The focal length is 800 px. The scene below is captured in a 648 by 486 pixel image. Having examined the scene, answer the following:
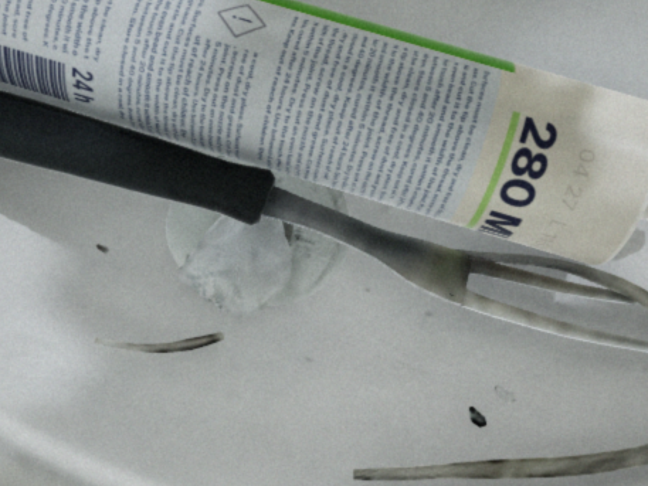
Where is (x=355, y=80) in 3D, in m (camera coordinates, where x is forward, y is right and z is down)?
(0.211, 0.008, -0.042)

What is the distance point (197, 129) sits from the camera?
0.727 ft

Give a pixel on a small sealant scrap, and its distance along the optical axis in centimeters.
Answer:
(203, 340), 24.2 centimeters

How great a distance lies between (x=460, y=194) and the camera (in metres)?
0.22

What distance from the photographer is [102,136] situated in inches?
8.82

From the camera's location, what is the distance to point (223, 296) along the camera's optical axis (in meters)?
0.25

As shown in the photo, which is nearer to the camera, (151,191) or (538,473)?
(538,473)

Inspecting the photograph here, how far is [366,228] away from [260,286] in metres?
0.05

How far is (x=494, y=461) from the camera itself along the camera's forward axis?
19.7 centimetres

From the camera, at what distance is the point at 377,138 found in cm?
21.2

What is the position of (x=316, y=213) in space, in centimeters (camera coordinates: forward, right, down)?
(22.5, -0.2, -0.8)

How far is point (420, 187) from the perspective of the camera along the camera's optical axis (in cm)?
21.9

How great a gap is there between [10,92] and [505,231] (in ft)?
0.49

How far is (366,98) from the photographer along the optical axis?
0.21 meters

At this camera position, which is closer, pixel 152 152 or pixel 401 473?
pixel 401 473
